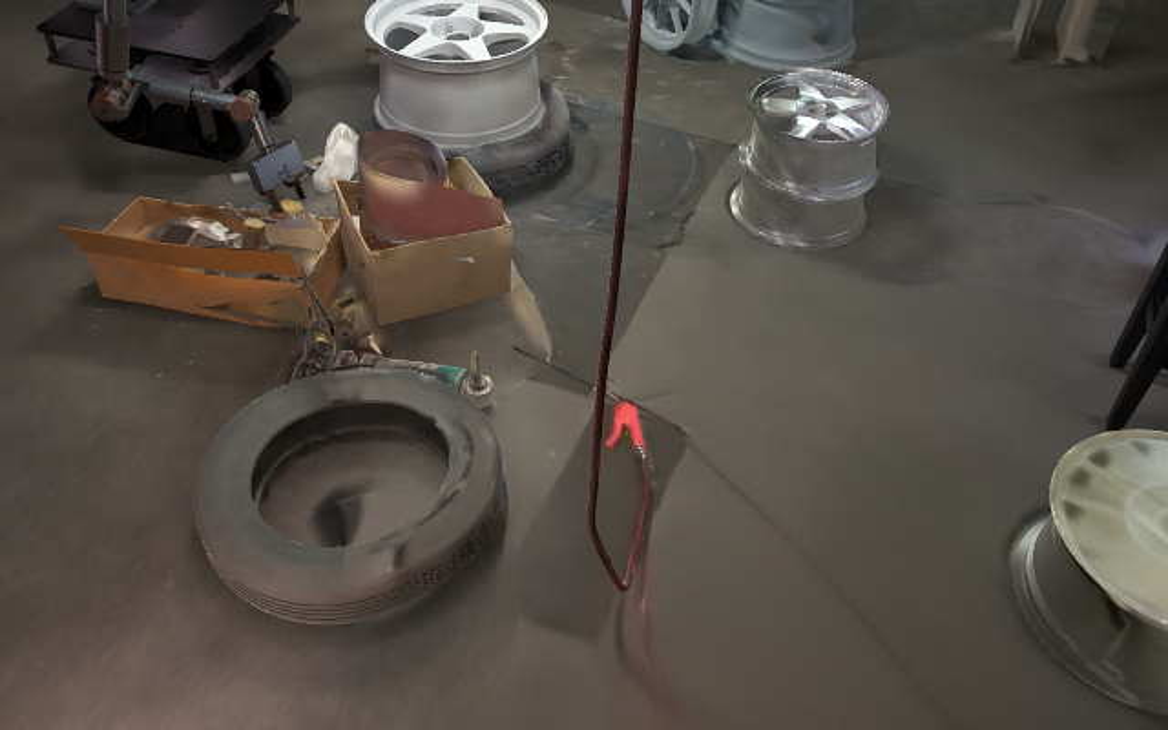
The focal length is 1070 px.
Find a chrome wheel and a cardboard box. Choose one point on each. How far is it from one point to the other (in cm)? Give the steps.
Chrome wheel: pixel (785, 161), depth ≈ 273.7 cm
Cardboard box: pixel (123, 265), depth ≈ 251.6 cm
Difference across the image ≈ 163.1 cm
Depth difference = 273.7 − 251.6 = 22.1 cm
Distance = √(difference across the image² + depth difference²) = √(163.1² + 22.1²) = 164.6 cm
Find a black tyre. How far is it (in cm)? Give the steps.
Location: (473, 446)
Edge pixels: (202, 543), (499, 444)
Size in pixels = √((499 − 202)² + (543 − 444)²) = 313 px
Physical size ≈ 58.3 cm
Distance from the camera = focal length × physical size ÷ size in pixels = 1070 × 58.3 ÷ 313 = 199.3 cm
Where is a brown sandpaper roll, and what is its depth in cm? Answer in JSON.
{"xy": [395, 207], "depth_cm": 248.1}
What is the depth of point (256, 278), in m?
2.45
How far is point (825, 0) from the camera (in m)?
3.45
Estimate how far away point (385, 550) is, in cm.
192.2
